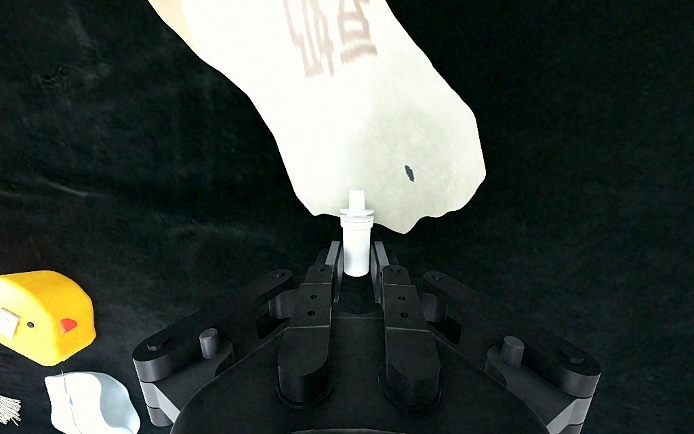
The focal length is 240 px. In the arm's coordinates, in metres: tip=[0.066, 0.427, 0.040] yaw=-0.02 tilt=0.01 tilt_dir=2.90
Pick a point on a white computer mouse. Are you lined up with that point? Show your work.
White computer mouse: pixel (101, 401)
Going straight down, the gripper lands at: (357, 255)
Gap right in the picture ≈ -0.250 m
Gap up in the picture ≈ -0.166 m
Picture right, in the arm's axes = (cos(yaw), sin(yaw)) = (cos(-0.02), sin(-0.02)) = (1.000, -0.020)
Picture up, in the arm's axes = (-sin(yaw), cos(yaw)) = (0.020, 1.000)
Move = gap right · picture right + gap up · picture up = -0.250 · (1.000, -0.020) + (-0.166) · (0.020, 1.000) = (-0.253, -0.161) m
New position = tip + move = (0.066, 0.427) + (-0.253, -0.161) = (-0.187, 0.266) m
Length of the move = √((-0.253)² + (-0.161)²) = 0.300 m
Lined up (within 0.02 m)? 0.300 ≥ 0.02, so no
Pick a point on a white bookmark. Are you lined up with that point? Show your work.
White bookmark: pixel (10, 407)
Going straight down, the gripper lands at: (357, 255)
Gap right in the picture ≈ -0.394 m
Gap up in the picture ≈ -0.210 m
Picture right, in the arm's axes = (cos(yaw), sin(yaw)) = (cos(-0.02), sin(-0.02)) = (1.000, -0.020)
Picture up, in the arm's axes = (-sin(yaw), cos(yaw)) = (0.020, 1.000)
Move = gap right · picture right + gap up · picture up = -0.394 · (1.000, -0.020) + (-0.210) · (0.020, 1.000) = (-0.398, -0.202) m
New position = tip + move = (0.066, 0.427) + (-0.398, -0.202) = (-0.332, 0.225) m
Length of the move = √((-0.398)² + (-0.202)²) = 0.446 m
Lined up (within 0.02 m)? 0.446 ≥ 0.02, so no
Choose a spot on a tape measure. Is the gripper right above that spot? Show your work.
Tape measure: pixel (63, 319)
Going straight down, the gripper lands at: (357, 255)
Gap right in the picture ≈ -0.255 m
Gap up in the picture ≈ -0.071 m
Picture right, in the arm's axes = (cos(yaw), sin(yaw)) = (cos(-0.02), sin(-0.02)) = (1.000, -0.020)
Picture up, in the arm's axes = (-sin(yaw), cos(yaw)) = (0.020, 1.000)
Move = gap right · picture right + gap up · picture up = -0.255 · (1.000, -0.020) + (-0.071) · (0.020, 1.000) = (-0.256, -0.066) m
New position = tip + move = (0.066, 0.427) + (-0.256, -0.066) = (-0.190, 0.361) m
Length of the move = √((-0.256)² + (-0.066)²) = 0.264 m
Lined up (within 0.02 m)? 0.264 ≥ 0.02, so no
